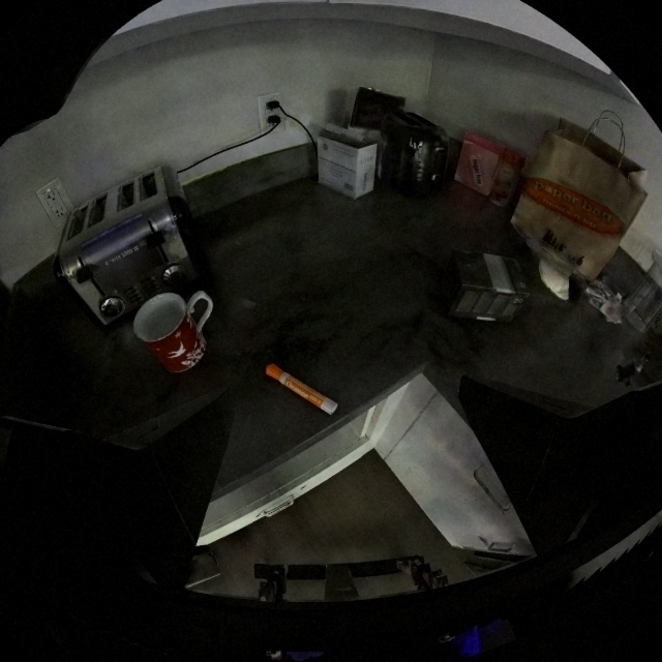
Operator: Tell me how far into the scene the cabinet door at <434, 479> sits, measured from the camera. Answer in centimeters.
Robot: 72.3
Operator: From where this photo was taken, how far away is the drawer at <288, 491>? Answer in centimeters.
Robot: 77.8
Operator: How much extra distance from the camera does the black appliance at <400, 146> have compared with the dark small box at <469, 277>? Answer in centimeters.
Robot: 19.2
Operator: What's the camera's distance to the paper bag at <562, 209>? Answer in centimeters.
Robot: 48.2
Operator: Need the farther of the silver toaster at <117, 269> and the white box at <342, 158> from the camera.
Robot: white box
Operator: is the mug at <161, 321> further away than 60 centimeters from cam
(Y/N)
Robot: N
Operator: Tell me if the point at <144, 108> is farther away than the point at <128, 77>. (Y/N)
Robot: Y
